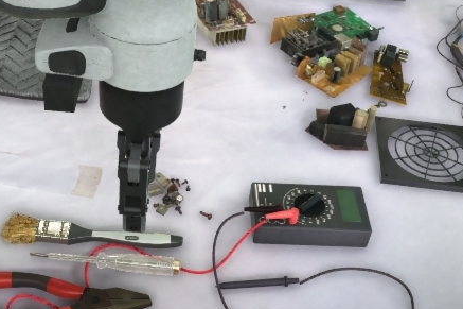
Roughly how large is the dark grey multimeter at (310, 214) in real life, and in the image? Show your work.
Real size: about 13.5 cm
Opposite edges: (250, 212), (368, 216)
Size in pixels = sqrt((368 - 250)^2 + (216 - 212)^2) = 118 px
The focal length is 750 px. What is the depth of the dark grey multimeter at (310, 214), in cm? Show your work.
Distance = focal length * real size / size in pixels = 750 * 13.5 / 118 = 85.8 cm
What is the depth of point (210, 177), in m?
0.93
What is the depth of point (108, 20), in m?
0.58
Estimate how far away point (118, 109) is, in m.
0.65
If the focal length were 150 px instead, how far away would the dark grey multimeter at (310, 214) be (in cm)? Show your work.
Distance = focal length * real size / size in pixels = 150 * 13.5 / 118 = 17.2 cm
